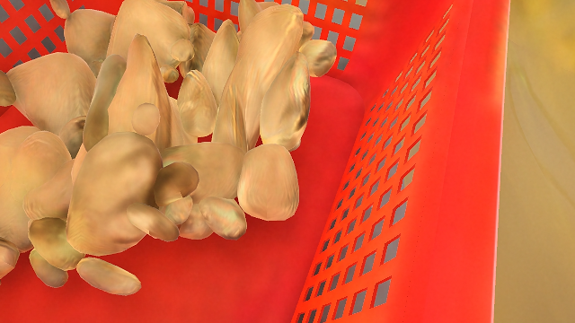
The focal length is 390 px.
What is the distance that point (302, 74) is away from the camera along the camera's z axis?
16.5cm

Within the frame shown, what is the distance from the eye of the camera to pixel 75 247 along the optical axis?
0.13 meters

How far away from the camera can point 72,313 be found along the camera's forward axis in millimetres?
149

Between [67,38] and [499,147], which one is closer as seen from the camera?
[499,147]

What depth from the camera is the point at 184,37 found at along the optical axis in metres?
0.19

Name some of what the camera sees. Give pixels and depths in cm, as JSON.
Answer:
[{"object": "tan branched ginger", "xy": [100, 212], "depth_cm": 12.9}]

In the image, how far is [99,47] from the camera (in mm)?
189

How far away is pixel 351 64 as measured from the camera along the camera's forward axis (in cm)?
22.1

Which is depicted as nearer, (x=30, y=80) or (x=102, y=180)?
(x=102, y=180)

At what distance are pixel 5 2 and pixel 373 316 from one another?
0.722 ft

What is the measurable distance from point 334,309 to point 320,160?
93mm

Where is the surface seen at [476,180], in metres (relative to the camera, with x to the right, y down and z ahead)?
(0.037, 0.004, 0.076)

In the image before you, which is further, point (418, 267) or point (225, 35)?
point (225, 35)

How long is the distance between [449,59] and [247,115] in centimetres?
8.7

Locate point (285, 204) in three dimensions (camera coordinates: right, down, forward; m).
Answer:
(-0.001, 0.016, 0.148)

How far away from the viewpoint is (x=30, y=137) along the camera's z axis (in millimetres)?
152

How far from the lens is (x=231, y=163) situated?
0.15 m

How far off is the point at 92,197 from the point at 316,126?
0.384 ft
